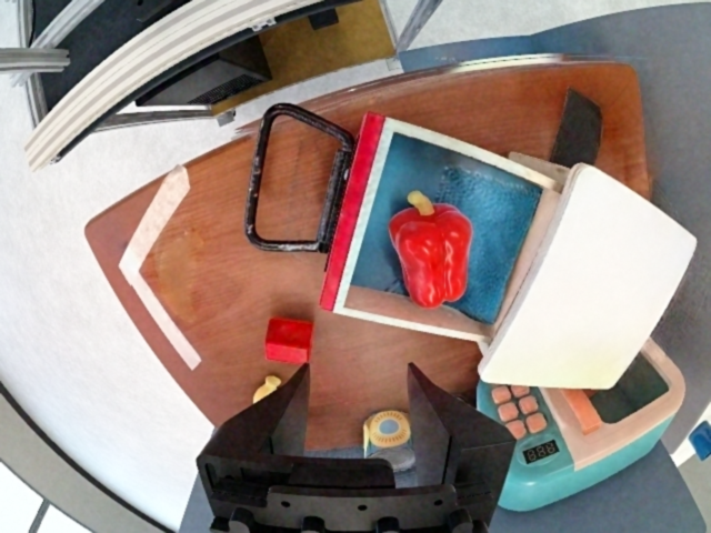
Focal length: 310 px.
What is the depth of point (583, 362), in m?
0.182
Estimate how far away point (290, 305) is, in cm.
27.9
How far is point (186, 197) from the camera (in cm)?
23.3
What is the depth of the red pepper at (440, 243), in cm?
17.3
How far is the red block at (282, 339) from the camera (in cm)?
25.8
